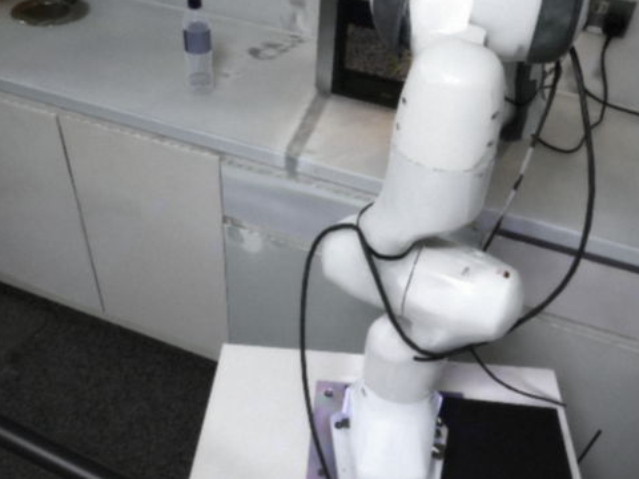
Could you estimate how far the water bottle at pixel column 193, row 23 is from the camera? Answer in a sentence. It's 144 centimeters away.
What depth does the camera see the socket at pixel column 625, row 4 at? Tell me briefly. Approximately 149 centimeters.
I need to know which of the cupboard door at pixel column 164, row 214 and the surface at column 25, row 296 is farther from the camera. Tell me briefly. Farther: the surface at column 25, row 296
